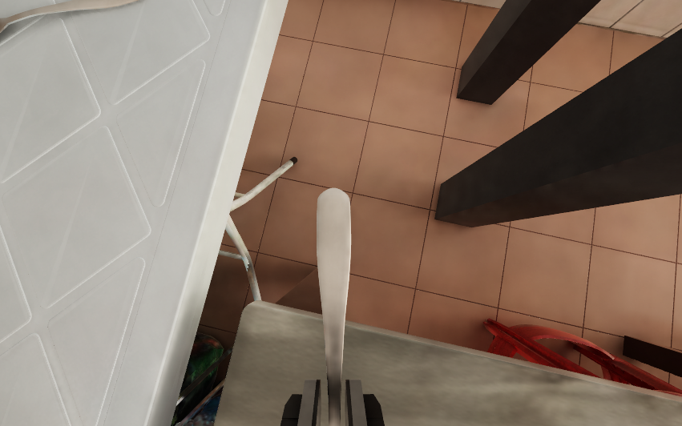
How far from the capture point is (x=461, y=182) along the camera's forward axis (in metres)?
0.80

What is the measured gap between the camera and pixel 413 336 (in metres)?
0.20

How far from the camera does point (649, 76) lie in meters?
0.32

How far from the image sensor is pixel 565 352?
35.47 inches

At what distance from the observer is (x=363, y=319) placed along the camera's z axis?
36.01 inches

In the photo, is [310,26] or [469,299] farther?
[310,26]

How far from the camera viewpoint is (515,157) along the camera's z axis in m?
0.55

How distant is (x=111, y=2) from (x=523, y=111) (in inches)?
48.92

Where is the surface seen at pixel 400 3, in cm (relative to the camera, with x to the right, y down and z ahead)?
(24.9, -88.4, 109.6)

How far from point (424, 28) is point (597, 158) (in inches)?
39.31

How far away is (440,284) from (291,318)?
859 mm

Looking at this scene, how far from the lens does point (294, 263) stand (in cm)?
94.2

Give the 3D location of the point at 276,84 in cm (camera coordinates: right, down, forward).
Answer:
(-26.4, -52.4, 104.4)

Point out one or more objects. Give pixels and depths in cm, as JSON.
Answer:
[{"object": "utensil", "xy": [339, 260], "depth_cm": 12.2}]

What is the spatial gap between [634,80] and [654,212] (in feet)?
3.37

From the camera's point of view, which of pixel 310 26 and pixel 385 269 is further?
pixel 310 26

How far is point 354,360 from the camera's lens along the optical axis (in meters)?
0.19

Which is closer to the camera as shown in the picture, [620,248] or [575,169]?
[575,169]
